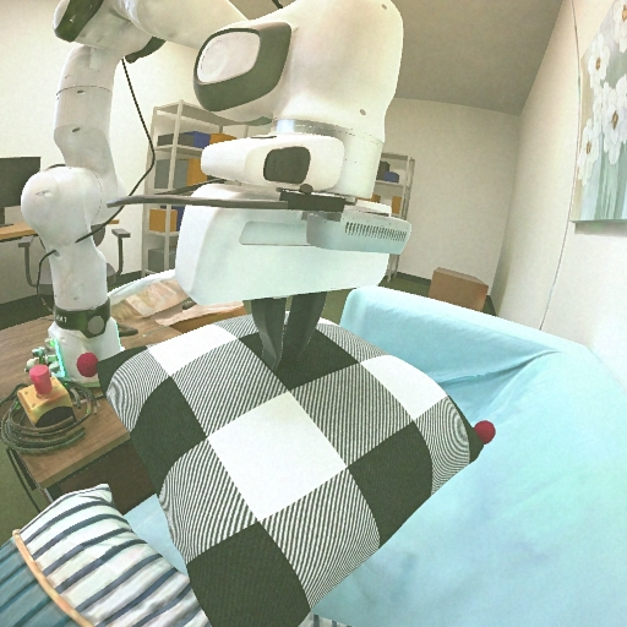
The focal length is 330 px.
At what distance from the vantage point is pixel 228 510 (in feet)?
0.597

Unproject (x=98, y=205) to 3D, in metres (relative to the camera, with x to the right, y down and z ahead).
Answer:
(-0.369, -0.186, 0.455)

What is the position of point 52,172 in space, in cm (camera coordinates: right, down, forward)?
(-39.3, -21.3, 34.7)

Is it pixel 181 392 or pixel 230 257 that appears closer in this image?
pixel 230 257

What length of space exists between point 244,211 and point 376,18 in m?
0.162

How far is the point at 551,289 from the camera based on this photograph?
1.423m

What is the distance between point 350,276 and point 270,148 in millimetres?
145

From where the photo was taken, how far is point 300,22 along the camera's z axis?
165 mm

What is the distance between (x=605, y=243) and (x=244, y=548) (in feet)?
4.486

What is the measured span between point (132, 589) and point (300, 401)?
0.270m

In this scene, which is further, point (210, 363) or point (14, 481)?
point (14, 481)

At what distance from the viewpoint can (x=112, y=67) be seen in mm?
373

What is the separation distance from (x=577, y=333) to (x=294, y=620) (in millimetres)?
1351

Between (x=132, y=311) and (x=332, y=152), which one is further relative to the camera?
(x=132, y=311)

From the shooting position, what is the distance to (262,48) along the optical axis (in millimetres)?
171

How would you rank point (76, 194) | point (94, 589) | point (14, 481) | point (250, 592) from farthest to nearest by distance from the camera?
1. point (14, 481)
2. point (76, 194)
3. point (94, 589)
4. point (250, 592)

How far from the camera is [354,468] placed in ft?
0.747

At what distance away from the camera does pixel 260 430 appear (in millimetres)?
228

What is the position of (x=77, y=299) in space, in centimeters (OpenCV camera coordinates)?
(-41.3, -2.5, 46.8)

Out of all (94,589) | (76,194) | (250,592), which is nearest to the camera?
(250,592)

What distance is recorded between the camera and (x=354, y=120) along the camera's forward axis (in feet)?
0.600

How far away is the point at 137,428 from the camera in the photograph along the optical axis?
0.886ft

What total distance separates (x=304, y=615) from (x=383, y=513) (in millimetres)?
105
